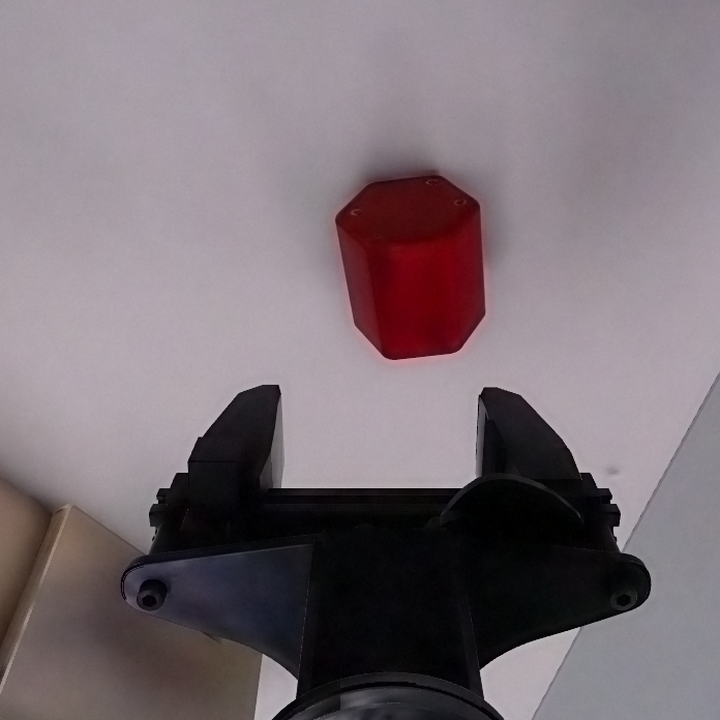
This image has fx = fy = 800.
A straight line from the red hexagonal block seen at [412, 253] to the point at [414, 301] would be 0.016 m long.
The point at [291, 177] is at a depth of 0.247 m.
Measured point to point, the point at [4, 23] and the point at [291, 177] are 0.088 m apart.
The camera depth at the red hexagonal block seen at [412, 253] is 0.219 m.
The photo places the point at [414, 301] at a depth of 0.230 m.
